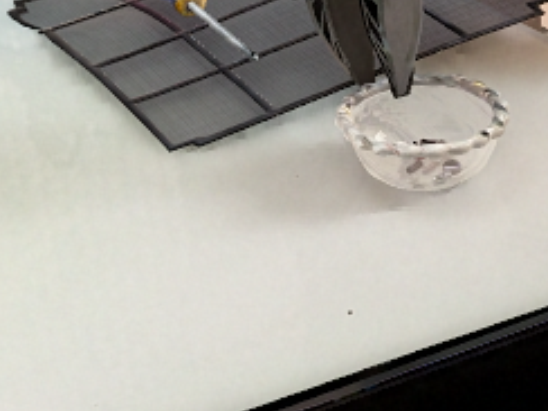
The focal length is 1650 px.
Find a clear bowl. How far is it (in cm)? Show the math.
Position in the image: (486, 120)
Edges: (344, 131), (505, 131)
Apparent size = 505 − 344 = 161 px
Actual size ≈ 8.1 cm
Distance from the camera = focal length × actual size / apparent size = 1650 × 8.1 / 161 = 83.0 cm
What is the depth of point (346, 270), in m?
0.818
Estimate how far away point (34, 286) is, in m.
0.849
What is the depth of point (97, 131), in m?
0.987
